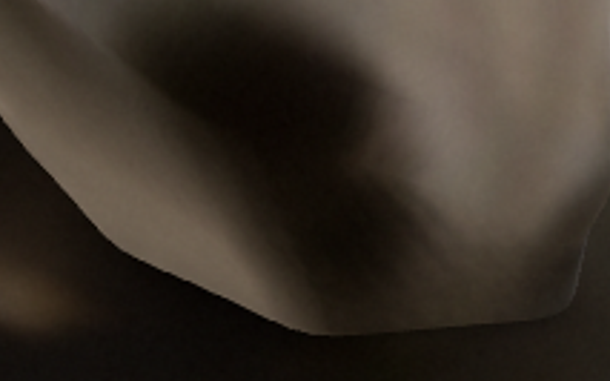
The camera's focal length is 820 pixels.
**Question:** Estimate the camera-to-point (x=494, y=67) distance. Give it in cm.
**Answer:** It's 17.3 centimetres away.

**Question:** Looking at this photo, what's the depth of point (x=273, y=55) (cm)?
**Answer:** Approximately 15.2 centimetres.

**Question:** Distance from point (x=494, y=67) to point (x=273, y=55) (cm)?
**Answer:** roughly 4.9 centimetres

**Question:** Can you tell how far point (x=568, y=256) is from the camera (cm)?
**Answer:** It's roughly 21.4 centimetres from the lens.

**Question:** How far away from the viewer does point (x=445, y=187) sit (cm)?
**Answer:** I'd estimate 18.7 centimetres.

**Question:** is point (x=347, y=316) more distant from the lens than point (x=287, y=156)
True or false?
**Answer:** true

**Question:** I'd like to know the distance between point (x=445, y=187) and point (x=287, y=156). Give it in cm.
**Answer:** It's about 3.9 centimetres.

